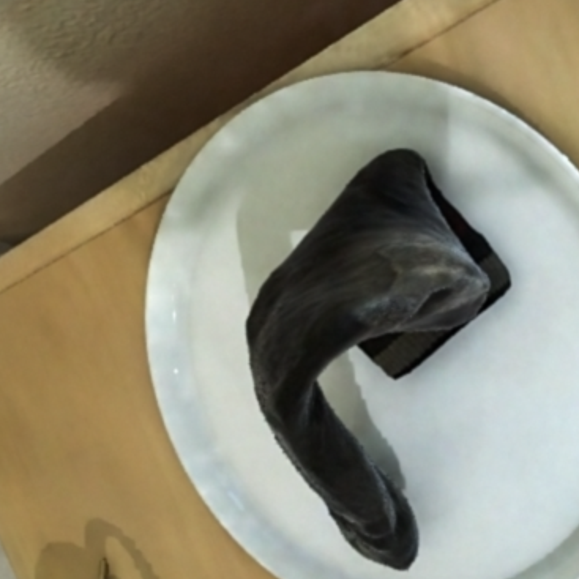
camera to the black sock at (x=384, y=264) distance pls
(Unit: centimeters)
20.3 cm
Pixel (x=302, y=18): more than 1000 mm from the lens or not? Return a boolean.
False
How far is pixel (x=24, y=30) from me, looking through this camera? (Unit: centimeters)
41.9 cm
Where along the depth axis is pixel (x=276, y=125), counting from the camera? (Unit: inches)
12.6 in
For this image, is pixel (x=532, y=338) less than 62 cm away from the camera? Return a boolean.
True
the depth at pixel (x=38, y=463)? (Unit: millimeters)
492 mm
